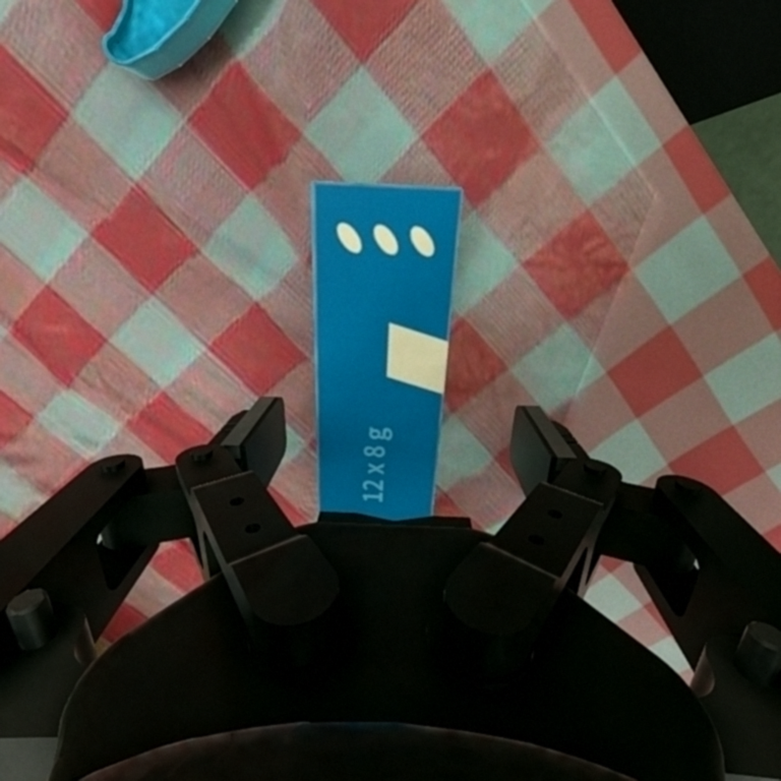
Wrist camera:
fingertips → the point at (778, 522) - 21.0 centimeters
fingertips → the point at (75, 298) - 15.1 centimeters
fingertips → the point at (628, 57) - 15.2 centimeters
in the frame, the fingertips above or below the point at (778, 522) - above
